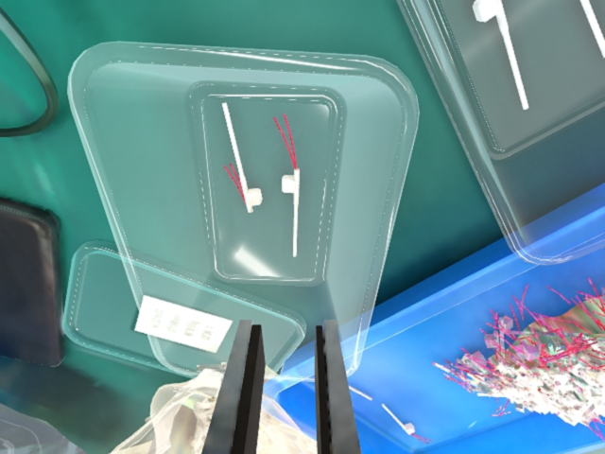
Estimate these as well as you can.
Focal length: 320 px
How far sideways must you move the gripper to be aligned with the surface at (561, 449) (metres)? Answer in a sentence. The left/right displacement of the surface at (561, 449) relative to the tool tip is 0.239 m to the right.
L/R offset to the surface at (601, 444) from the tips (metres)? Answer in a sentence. Lining my fingers up with the surface at (601, 444) takes a sideways move of 0.264 m to the right.
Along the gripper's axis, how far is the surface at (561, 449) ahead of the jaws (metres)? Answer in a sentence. Measured along the approach axis, the fingertips are short of the surface at (561, 449) by 0.060 m.
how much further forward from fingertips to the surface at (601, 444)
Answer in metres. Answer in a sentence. The along-axis distance from the fingertips to the surface at (601, 444) works out to 0.057 m.
